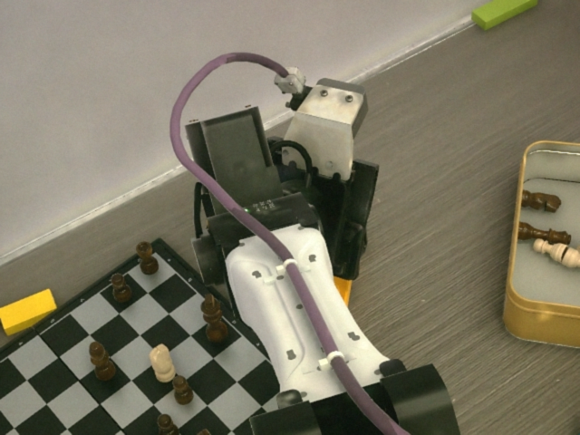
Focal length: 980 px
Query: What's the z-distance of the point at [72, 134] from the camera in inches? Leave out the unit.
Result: 36.5
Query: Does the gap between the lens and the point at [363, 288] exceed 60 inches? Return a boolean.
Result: false
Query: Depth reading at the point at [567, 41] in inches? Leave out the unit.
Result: 42.1
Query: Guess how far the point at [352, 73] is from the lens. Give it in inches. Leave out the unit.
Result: 43.4
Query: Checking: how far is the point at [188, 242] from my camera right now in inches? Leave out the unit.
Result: 36.8
